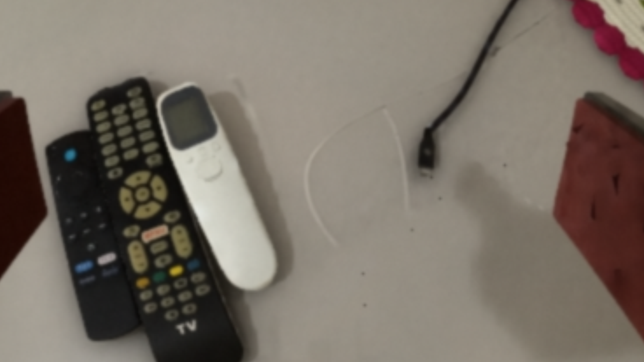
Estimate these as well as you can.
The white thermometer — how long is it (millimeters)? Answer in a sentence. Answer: The maximum extent of the white thermometer is roughly 137 millimeters.
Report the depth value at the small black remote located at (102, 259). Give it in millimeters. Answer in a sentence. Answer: From the lens, the small black remote located at (102, 259) is about 299 millimeters away.
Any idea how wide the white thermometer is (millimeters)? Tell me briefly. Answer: The white thermometer measures 35 millimeters across.
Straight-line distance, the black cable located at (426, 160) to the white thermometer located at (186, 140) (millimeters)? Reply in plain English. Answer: Straight-line distance, the black cable located at (426, 160) to the white thermometer located at (186, 140): 153 millimeters.
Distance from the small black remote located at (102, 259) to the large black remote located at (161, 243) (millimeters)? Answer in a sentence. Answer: From the large black remote located at (161, 243) to the small black remote located at (102, 259) it is 41 millimeters.
